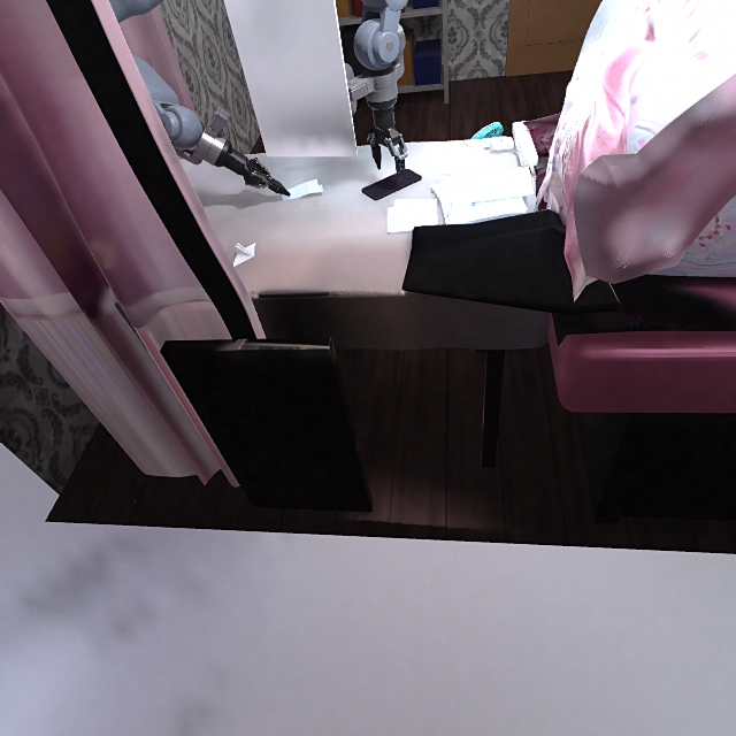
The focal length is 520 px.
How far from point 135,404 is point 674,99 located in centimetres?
135.2

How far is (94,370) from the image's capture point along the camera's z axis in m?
1.315

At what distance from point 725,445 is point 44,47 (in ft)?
4.621

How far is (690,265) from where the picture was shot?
3.090ft

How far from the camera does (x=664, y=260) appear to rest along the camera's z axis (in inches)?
31.87

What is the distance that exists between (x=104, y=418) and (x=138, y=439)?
11.7cm

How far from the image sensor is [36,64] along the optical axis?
0.797 meters

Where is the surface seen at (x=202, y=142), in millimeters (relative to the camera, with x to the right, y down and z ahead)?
(-389, -533, 1237)

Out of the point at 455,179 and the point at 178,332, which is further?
the point at 455,179

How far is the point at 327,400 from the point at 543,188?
2.182ft

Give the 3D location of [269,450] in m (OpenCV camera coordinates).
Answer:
(-0.251, 0.210, 1.337)

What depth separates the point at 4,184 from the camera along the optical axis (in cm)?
90.8

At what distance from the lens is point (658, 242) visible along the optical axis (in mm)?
792

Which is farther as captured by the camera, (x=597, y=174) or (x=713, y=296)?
(x=713, y=296)

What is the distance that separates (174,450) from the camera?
1.577m

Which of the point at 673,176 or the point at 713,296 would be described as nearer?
the point at 673,176

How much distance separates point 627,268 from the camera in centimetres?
81.4
